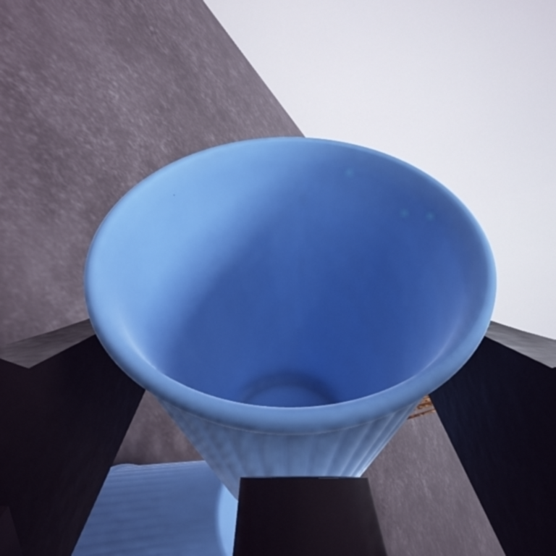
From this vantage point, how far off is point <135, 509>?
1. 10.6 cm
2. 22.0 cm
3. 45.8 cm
2.
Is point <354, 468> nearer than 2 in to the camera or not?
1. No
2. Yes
1.
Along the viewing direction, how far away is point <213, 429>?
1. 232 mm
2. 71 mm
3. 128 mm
2.
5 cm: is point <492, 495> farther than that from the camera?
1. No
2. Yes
2.
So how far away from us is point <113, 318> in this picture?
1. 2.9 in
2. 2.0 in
1.
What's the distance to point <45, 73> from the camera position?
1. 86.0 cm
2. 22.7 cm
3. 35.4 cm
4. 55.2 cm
3.
